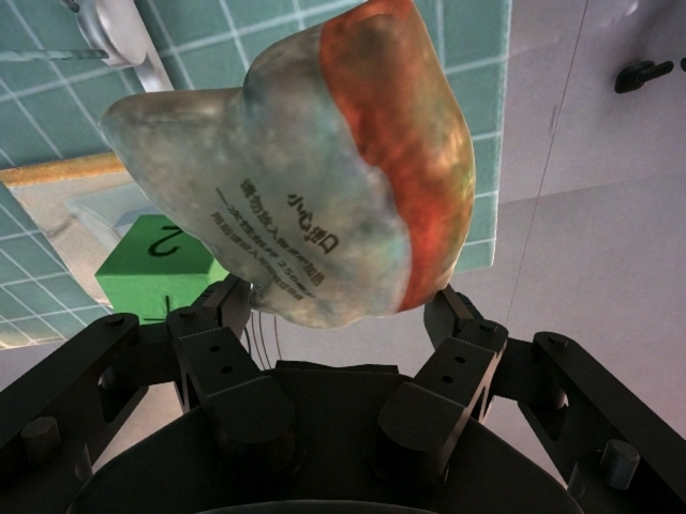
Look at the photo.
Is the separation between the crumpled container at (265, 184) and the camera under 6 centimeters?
nope
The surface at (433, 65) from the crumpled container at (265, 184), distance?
around 5.3 centimeters
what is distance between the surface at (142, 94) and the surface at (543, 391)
around 14.1 centimeters
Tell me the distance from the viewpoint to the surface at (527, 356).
around 10.3 centimeters
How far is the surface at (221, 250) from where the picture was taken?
around 11.8 centimeters
